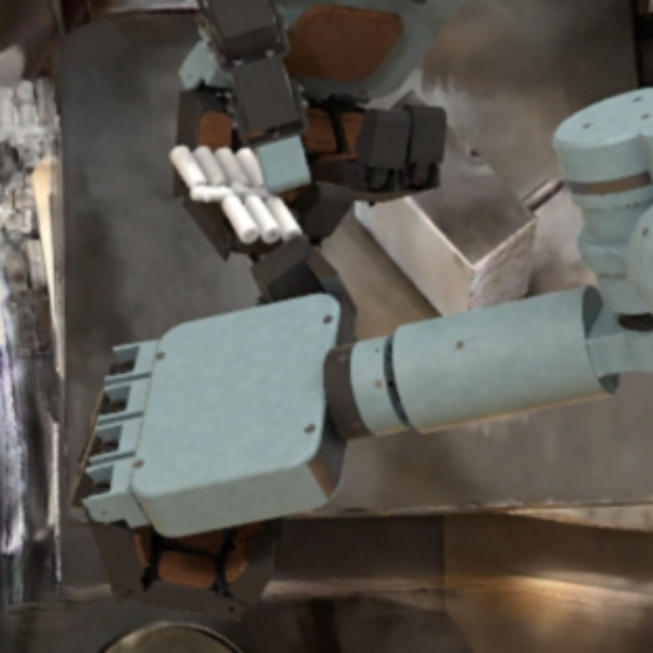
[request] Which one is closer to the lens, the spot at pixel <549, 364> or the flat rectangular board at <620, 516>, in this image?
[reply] The spot at pixel <549, 364>
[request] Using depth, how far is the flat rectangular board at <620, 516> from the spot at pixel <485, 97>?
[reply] 0.8 feet
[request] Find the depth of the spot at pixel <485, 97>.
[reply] 6.7 feet
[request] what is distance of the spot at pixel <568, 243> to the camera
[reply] 6.6 feet
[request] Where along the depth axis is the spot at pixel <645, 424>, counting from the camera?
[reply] 6.4 feet
